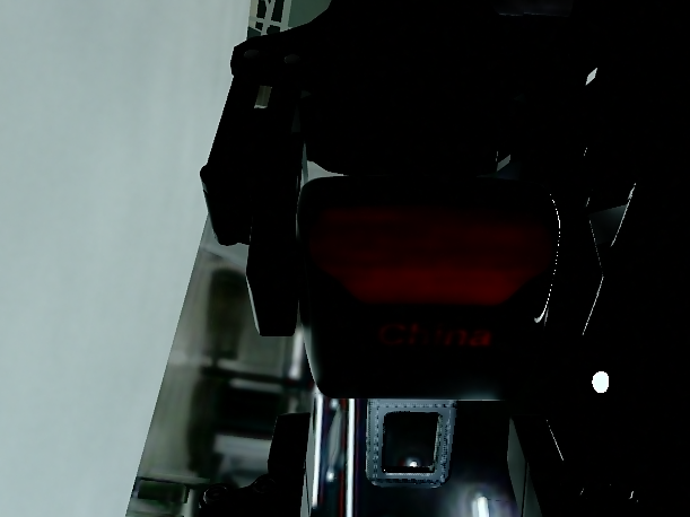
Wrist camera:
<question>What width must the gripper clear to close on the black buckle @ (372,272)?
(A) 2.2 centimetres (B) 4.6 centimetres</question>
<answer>(B)</answer>
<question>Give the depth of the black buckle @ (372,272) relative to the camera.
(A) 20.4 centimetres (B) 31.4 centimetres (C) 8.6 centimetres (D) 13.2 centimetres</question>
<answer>(D)</answer>
